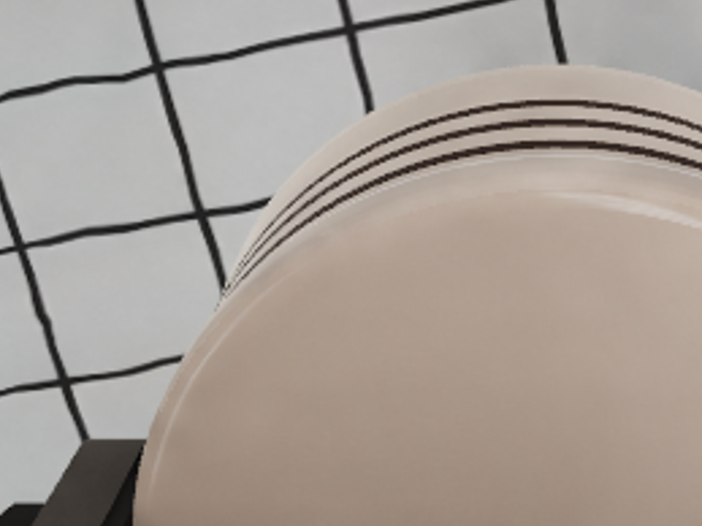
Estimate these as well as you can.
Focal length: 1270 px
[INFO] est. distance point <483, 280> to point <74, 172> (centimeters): 25
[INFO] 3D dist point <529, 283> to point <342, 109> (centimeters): 23
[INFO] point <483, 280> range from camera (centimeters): 8
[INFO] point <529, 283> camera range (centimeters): 8
